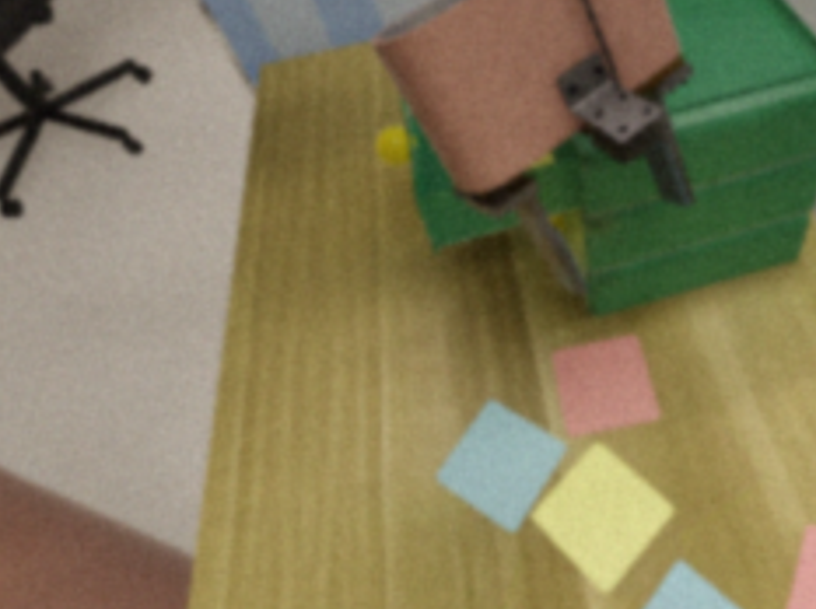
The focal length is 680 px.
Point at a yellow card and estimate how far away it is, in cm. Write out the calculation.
Pixel: (611, 526)
Opposite edges: (567, 555), (638, 476)
Apparent size = √((638 − 567)² + (555 − 476)²) = 106 px
Actual size ≈ 7.8 cm
Distance = focal length × actual size / apparent size = 680 × 7.8 / 106 = 50.0 cm
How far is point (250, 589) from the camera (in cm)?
51.2
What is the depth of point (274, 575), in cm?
51.5
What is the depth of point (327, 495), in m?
0.547
